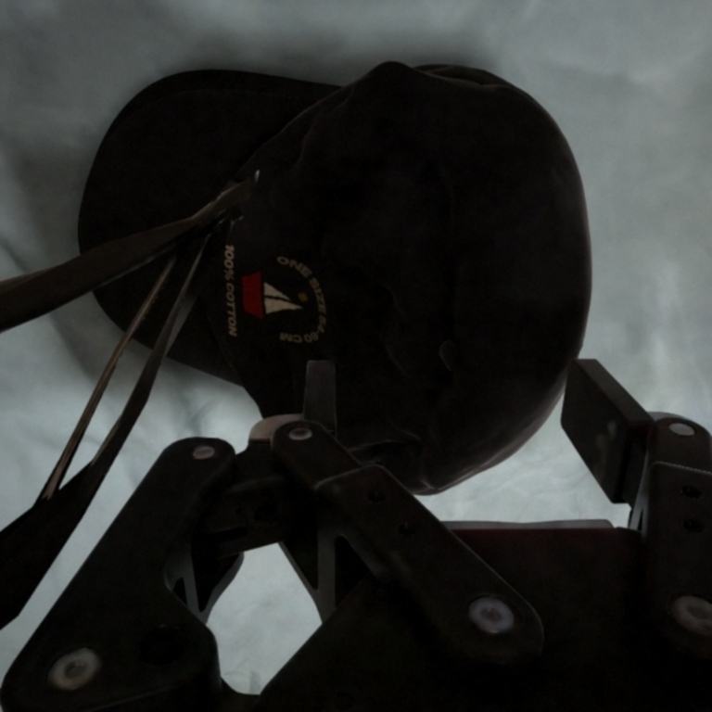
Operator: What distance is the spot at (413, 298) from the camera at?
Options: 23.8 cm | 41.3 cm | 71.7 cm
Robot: 23.8 cm
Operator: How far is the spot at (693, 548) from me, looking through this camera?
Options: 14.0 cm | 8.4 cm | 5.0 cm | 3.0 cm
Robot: 8.4 cm
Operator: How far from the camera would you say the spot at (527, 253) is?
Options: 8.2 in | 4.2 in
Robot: 8.2 in
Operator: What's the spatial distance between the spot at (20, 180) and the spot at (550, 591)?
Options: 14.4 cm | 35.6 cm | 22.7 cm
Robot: 35.6 cm
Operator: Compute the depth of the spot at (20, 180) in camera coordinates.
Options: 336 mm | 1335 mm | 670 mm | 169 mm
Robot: 336 mm
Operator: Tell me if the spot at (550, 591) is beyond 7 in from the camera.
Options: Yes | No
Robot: No
